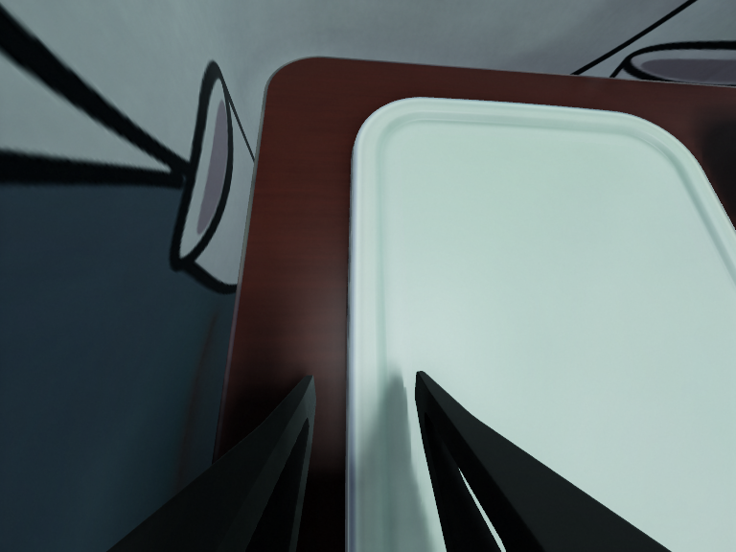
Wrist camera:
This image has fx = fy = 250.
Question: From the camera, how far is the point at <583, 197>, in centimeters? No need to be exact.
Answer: 16 cm

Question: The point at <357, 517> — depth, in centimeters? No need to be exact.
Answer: 10 cm

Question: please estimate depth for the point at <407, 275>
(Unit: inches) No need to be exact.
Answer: 5 in

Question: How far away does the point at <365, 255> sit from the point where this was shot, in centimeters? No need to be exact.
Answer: 13 cm

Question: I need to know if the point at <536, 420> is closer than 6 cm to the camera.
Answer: no

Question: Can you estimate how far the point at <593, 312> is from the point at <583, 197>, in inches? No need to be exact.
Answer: 3 in

